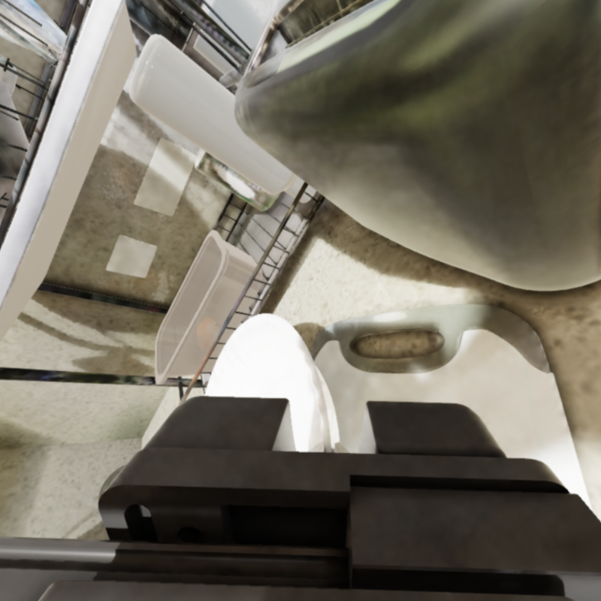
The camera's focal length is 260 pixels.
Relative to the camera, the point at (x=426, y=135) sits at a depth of 0.065 metres.
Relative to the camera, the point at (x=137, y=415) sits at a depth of 0.718 metres.
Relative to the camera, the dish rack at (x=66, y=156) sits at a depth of 0.250 metres.
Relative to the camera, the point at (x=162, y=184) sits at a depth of 0.476 metres.
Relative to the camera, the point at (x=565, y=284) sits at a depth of 0.132 metres.
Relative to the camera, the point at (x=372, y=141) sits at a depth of 0.081 metres.
